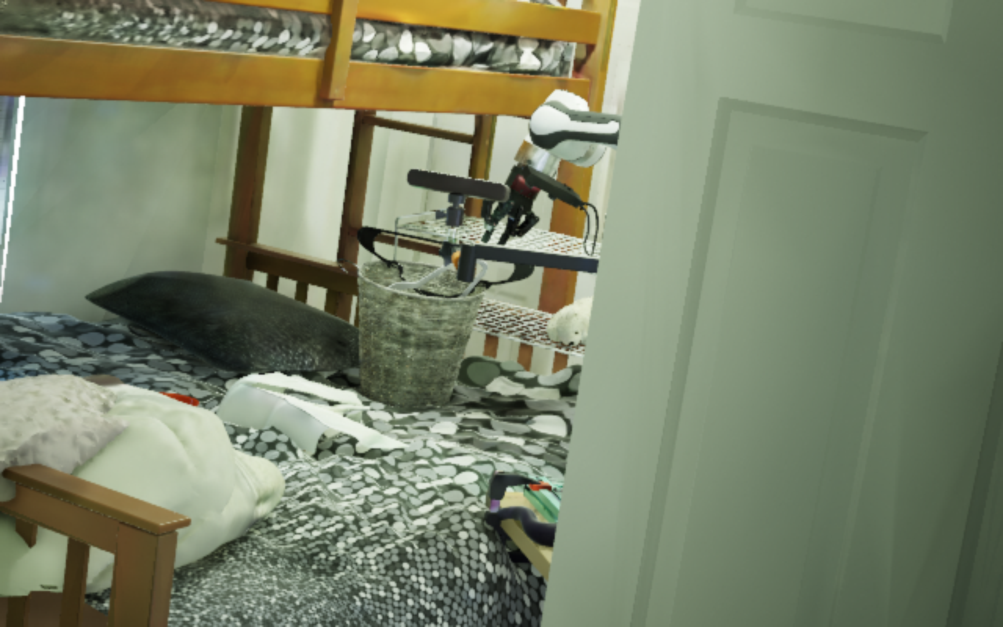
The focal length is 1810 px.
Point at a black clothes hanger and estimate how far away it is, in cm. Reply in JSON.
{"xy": [365, 240], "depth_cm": 398.9}
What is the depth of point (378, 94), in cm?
354.4
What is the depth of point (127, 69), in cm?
294.2
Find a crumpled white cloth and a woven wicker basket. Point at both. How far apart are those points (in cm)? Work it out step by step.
Crumpled white cloth: at (251, 394), depth ≈ 341.0 cm
Woven wicker basket: at (464, 312), depth ≈ 381.7 cm
Gap across the image ≈ 42.2 cm
Depth gap = 381.7 - 341.0 = 40.7 cm
Total distance = √(gap across the image² + depth gap²) = √(42.2² + 40.7²) = 58.6 cm
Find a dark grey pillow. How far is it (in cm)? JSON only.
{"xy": [242, 322], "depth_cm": 392.1}
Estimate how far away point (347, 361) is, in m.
4.006
